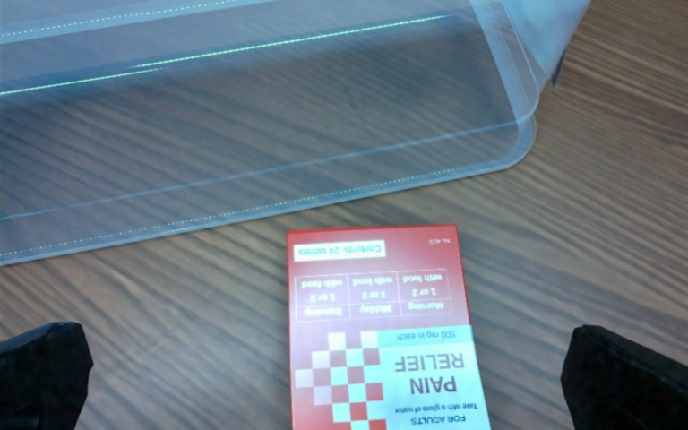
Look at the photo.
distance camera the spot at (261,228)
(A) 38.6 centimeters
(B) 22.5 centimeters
B
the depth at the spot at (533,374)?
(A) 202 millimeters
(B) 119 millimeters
A
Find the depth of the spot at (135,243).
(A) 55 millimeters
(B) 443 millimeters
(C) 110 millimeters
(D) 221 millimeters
D
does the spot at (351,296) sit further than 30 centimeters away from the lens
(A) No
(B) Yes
A
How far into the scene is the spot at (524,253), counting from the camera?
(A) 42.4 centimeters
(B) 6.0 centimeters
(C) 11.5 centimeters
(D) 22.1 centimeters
D
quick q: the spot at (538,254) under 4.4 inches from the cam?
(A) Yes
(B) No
B
